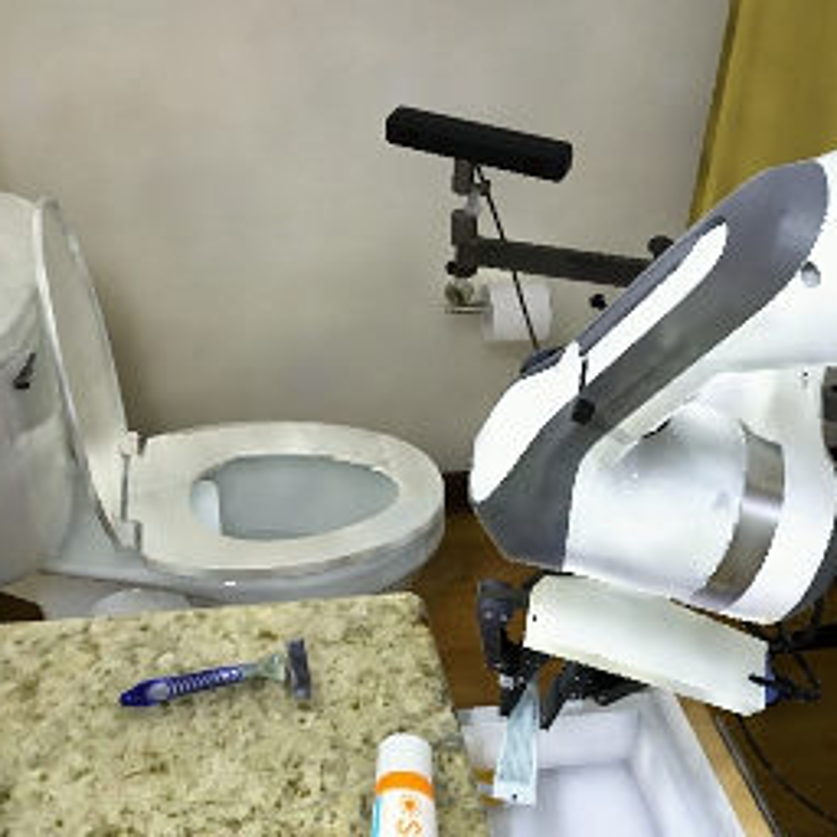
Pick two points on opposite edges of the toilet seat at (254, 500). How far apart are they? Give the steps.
Actual span ≈ 43.7 cm
Opposite edges: (127, 500), (444, 500)
Apparent span = 444 - 127 = 317 px
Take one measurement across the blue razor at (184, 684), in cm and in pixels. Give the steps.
Actual span ≈ 11.0 cm
Opposite edges: (118, 696), (284, 667)
Apparent span = √((284 - 118)² + (696 - 667)²) = 169 px
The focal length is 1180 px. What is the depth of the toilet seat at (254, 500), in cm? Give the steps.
Depth = focal length × actual span / apparent span = 1180 × 43.7 / 317 = 162.7 cm
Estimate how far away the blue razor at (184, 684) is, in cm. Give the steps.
Depth = focal length × actual span / apparent span = 1180 × 11.0 / 169 = 76.8 cm
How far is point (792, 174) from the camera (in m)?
0.419
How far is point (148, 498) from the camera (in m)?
1.618
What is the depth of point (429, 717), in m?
0.781
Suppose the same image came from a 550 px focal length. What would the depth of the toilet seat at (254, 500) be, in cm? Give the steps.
Depth = focal length × actual span / apparent span = 550 × 43.7 / 317 = 75.8 cm
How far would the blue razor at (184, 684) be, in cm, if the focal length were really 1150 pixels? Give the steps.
Depth = focal length × actual span / apparent span = 1150 × 11.0 / 169 = 74.9 cm
